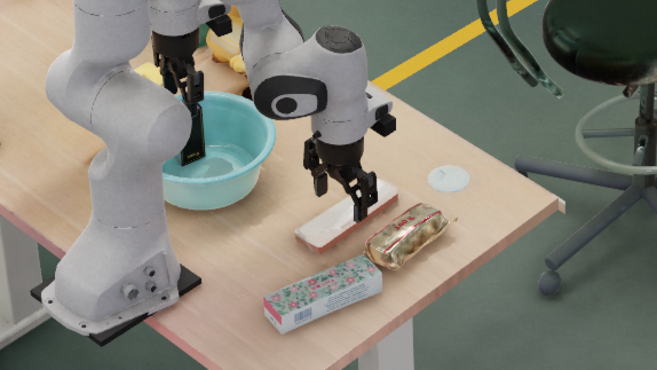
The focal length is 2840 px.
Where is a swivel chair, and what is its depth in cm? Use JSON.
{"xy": [603, 26], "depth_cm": 521.0}
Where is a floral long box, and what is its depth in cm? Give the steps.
Position in the image: (294, 308)
Opposite edges: (266, 317), (378, 269)
Apparent span = sqrt((378 - 266)^2 + (317 - 269)^2) = 122 px
True span: about 18.7 cm
Depth = focal length * true span / apparent span = 2840 * 18.7 / 122 = 435.3 cm
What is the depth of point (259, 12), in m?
4.295
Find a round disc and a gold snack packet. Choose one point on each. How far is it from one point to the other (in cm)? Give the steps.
Round disc: pixel (451, 180), depth: about 456.4 cm
Gold snack packet: pixel (410, 229), depth: about 441.4 cm
Gap in the image plane: about 10.5 cm
Depth gap = 456.4 - 441.4 = 15.0 cm
Straight-line distance = sqrt(gap in the image plane^2 + depth gap^2) = sqrt(10.5^2 + 15.0^2) = 18.3 cm
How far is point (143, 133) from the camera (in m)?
4.112
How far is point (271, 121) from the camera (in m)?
4.562
